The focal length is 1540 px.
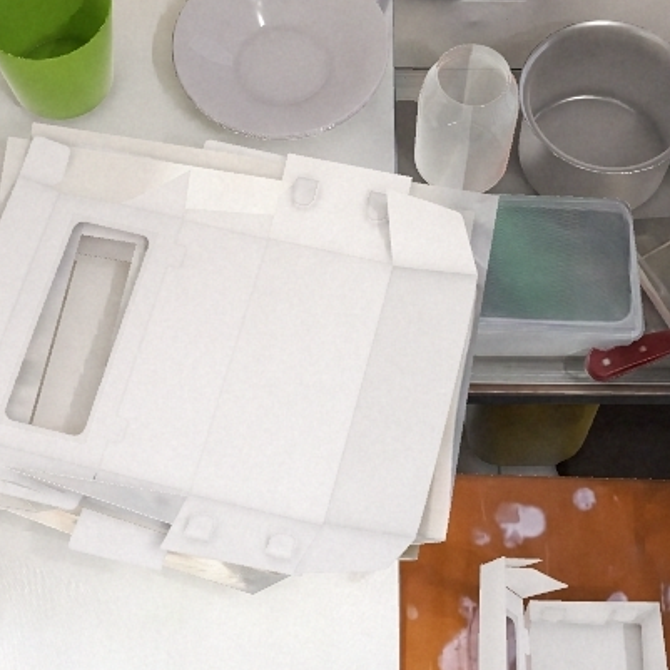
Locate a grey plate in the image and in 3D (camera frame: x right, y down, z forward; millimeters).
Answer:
(313, 67), at (-22, -275, 1582)

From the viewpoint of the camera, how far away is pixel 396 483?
51.81 inches

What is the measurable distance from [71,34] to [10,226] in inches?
11.25

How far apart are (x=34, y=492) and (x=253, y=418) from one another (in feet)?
0.65

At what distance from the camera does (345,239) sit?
1413 mm

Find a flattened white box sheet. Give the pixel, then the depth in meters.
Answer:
(326,456), 1.335 meters

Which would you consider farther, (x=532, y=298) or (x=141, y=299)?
(x=532, y=298)

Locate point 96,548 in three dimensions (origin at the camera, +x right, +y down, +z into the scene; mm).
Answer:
(-198, 177, 1282)

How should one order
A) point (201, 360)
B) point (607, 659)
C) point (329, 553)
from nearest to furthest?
1. point (329, 553)
2. point (201, 360)
3. point (607, 659)

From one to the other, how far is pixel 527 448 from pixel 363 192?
0.95 m

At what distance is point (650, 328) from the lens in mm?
1632

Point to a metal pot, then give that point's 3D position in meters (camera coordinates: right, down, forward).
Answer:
(602,96), at (0.303, -0.271, 1.745)

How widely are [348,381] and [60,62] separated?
413mm

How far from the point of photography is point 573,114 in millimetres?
1739

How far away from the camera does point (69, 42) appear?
1.60 metres

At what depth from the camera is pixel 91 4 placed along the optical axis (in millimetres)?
1549

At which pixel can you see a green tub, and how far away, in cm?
[65, 20], 158.6 cm

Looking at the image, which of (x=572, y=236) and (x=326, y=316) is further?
(x=572, y=236)

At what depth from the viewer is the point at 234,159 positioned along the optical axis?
4.700ft

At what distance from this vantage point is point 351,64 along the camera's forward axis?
5.129 feet

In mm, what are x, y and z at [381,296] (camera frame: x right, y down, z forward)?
(42, -35, 1396)
